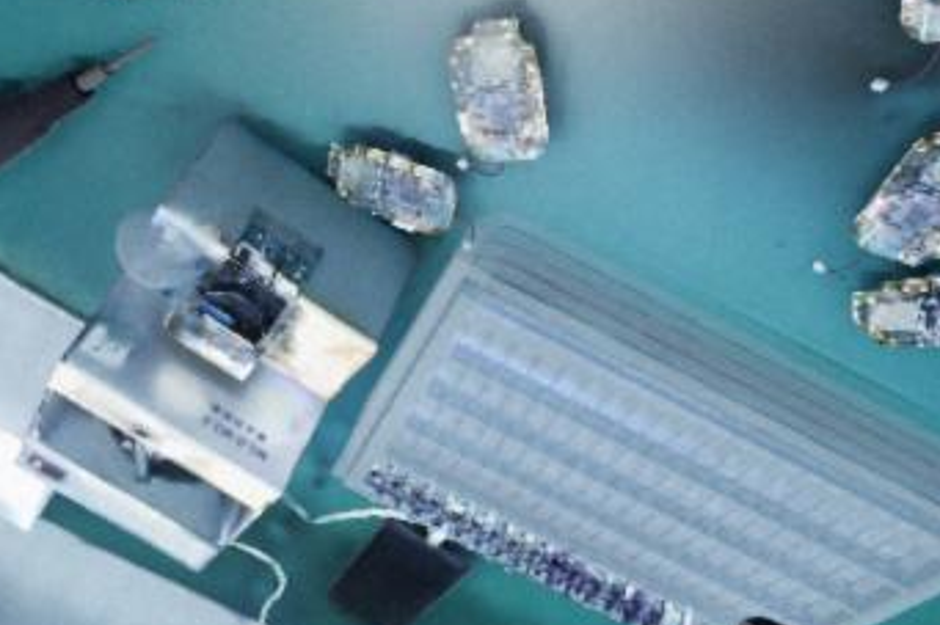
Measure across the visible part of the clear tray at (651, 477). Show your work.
Real size: about 30.7 cm
Edge pixels: (392, 367), (883, 619)
Apparent size = sqrt((883 - 392)^2 + (619 - 367)^2) = 552 px
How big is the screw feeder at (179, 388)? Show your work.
Real size: about 22.7 cm
Edge pixels: (97, 514), (319, 179)
Apparent size = sqrt((319 - 97)^2 + (514 - 179)^2) = 402 px
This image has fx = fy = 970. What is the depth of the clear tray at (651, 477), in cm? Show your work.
Distance from the camera = focal length * real size / apparent size = 970 * 30.7 / 552 = 53.9 cm
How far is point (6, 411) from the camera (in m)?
0.615
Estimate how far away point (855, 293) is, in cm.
43.7
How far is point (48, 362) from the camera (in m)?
0.643
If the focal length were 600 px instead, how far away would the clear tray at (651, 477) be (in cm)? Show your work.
Distance from the camera = focal length * real size / apparent size = 600 * 30.7 / 552 = 33.4 cm
